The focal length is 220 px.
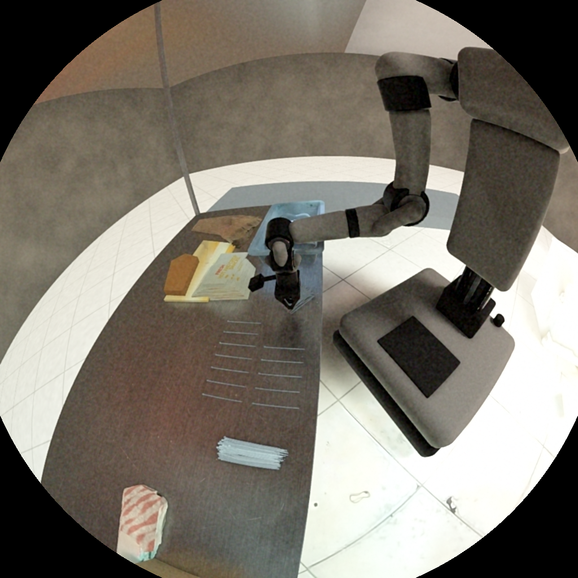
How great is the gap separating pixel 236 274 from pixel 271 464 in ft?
1.964

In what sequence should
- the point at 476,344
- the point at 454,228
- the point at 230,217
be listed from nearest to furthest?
the point at 454,228 → the point at 476,344 → the point at 230,217

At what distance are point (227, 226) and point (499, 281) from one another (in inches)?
44.59

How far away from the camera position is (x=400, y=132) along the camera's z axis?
267 mm

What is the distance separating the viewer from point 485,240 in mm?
267

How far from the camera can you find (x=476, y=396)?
0.343 meters

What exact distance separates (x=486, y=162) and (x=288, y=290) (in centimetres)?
52.9

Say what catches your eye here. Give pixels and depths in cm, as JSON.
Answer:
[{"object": "brown crumpled sheet", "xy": [244, 227], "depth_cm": 105.8}]

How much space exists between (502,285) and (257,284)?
57.0 centimetres

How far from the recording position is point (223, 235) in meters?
1.048

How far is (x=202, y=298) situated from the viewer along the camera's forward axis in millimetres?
755

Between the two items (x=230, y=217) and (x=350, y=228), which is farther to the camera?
(x=230, y=217)

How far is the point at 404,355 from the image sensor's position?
46.4 cm

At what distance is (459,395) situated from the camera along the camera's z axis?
1.179 feet

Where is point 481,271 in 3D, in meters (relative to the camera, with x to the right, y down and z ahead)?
(0.361, -0.032, 0.295)

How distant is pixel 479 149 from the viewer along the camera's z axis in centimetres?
20.1

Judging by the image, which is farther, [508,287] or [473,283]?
[473,283]

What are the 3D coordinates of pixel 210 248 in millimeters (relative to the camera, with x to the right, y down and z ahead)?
(-390, -200, 1017)
